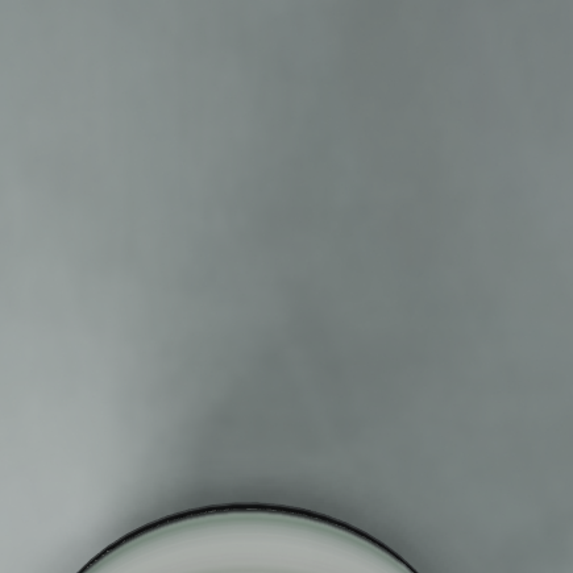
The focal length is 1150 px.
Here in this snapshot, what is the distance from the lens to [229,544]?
115 mm

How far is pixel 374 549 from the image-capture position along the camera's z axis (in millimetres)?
123

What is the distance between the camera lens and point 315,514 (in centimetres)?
12.5

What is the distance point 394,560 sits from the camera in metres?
0.124

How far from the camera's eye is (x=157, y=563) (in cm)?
11.4

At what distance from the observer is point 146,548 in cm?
11.9

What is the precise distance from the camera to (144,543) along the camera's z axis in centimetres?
12.0

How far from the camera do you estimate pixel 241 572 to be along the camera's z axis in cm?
10.9
